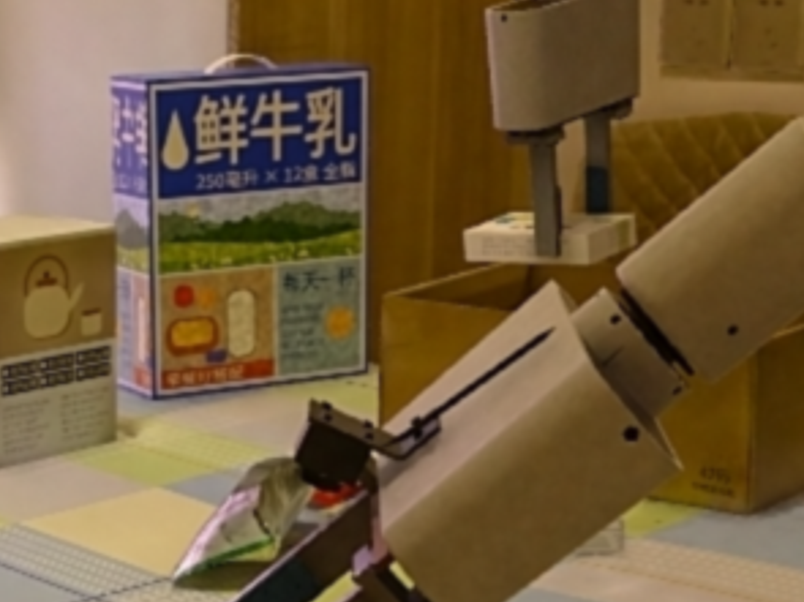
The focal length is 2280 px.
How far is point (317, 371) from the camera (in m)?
2.122
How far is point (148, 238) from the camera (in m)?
2.013
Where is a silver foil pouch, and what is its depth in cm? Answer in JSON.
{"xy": [252, 535], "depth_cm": 153.0}
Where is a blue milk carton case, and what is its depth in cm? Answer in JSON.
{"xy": [227, 219], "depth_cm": 204.0}
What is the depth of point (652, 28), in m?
2.407
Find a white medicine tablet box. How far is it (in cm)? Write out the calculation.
Pixel: (584, 246)
Opposite edges: (464, 238), (634, 238)
Size in the image = 634 - 464 = 170 px
True size ≈ 13.1 cm
Depth = focal length · true size / size in the image = 2280 · 13.1 / 170 = 175.7 cm
